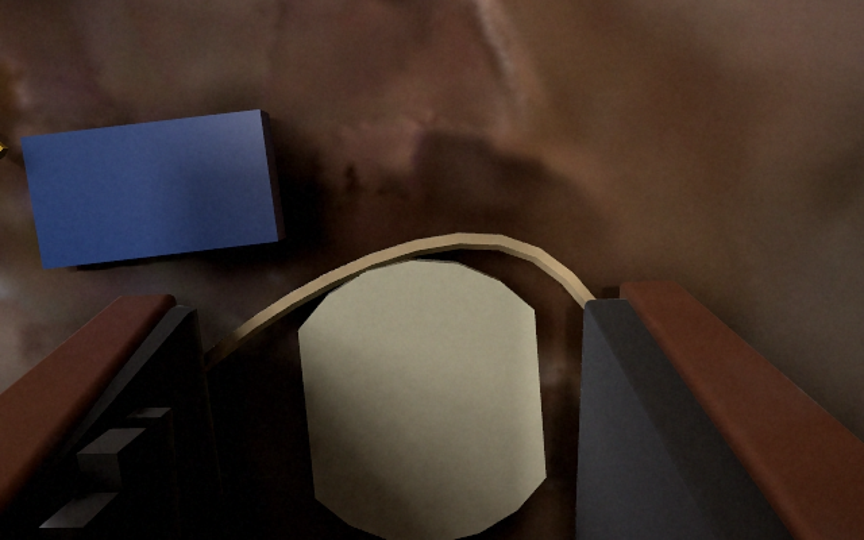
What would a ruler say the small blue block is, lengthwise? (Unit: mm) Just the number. 19
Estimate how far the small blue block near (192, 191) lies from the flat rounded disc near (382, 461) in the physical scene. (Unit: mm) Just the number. 26
